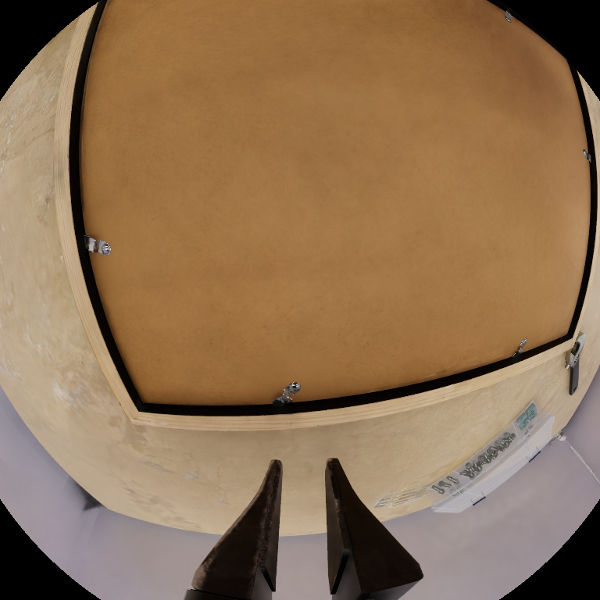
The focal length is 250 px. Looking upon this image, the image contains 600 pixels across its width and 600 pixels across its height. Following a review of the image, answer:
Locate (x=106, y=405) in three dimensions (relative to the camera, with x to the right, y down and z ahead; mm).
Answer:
(-171, 93, 158)

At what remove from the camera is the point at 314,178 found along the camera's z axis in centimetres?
10.0

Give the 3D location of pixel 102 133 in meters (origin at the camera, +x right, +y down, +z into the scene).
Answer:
(-0.104, -0.087, 0.080)

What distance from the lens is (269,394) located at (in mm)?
141

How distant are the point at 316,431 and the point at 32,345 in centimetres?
27.6

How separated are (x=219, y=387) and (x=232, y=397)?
1.0 centimetres

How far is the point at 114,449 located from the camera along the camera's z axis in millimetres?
183

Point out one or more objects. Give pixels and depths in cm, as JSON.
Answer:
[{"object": "black handled adjustable wrench", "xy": [569, 358], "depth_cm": 17.7}, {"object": "clear plastic organizer box", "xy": [463, 494], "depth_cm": 19.9}]

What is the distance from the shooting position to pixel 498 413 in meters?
0.201

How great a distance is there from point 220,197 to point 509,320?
204 millimetres

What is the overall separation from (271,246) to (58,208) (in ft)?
0.410

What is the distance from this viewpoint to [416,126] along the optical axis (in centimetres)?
9.2

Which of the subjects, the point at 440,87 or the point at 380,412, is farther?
the point at 380,412

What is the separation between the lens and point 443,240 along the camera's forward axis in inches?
4.48

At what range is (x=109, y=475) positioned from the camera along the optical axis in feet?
0.685

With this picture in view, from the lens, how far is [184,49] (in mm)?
68

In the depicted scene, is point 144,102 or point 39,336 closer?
point 144,102

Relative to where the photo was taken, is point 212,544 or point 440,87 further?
point 212,544
